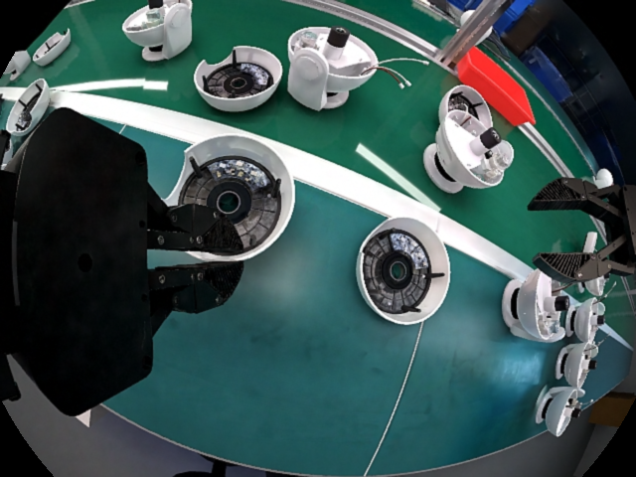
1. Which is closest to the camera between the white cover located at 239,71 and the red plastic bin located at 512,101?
The white cover
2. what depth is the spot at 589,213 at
About 5.7 inches
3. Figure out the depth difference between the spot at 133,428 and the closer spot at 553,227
About 9.1 inches
